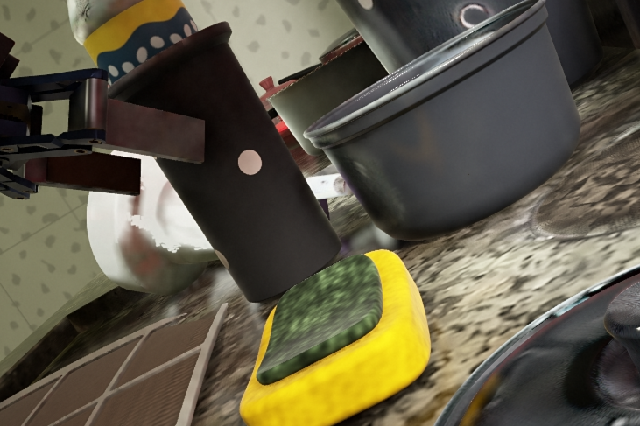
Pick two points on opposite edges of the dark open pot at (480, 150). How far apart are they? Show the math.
True span ≈ 11.4 cm
Edges: (354, 194), (564, 74)
Span in the image = √((564 - 354)² + (194 - 74)²) = 242 px
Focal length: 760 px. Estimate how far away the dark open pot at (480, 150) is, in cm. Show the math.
Distance = focal length · true span / span in the image = 760 · 11.4 / 242 = 35.8 cm
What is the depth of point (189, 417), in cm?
31.3
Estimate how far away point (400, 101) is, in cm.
32.9
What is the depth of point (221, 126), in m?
0.40
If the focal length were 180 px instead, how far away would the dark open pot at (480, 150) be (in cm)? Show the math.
Distance = focal length · true span / span in the image = 180 · 11.4 / 242 = 8.5 cm
